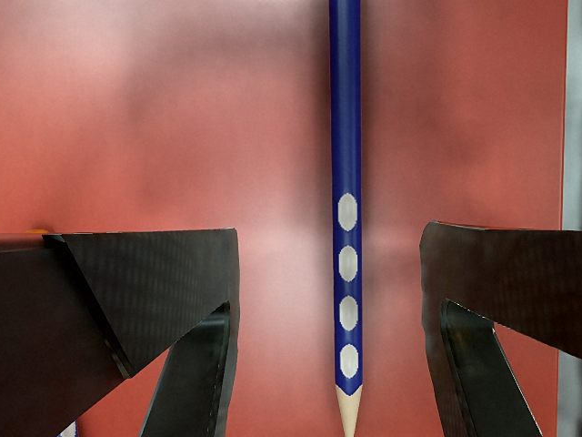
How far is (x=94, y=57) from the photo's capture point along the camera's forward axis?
5.56 inches

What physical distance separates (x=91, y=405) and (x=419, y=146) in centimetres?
12.3

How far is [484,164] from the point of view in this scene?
142mm

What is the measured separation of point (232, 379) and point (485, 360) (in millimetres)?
34

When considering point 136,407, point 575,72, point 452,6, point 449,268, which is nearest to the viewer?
point 449,268

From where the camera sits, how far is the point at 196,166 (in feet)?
0.478

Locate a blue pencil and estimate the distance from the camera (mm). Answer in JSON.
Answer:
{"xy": [349, 97], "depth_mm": 133}

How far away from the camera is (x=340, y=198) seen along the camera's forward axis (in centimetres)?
13.8

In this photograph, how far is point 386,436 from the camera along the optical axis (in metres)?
0.159

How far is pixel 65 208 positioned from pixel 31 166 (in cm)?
1.4

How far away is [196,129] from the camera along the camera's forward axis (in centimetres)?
14.4

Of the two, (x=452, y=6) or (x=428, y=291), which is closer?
(x=428, y=291)

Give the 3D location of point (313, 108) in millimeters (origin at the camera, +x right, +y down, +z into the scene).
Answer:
(6, -28, 141)

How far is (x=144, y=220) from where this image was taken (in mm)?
149

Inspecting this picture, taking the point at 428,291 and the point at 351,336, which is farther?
the point at 351,336

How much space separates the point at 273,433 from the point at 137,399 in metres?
0.041

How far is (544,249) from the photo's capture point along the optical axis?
0.045m

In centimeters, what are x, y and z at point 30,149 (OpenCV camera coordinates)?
(-6.9, -1.8, 14.7)
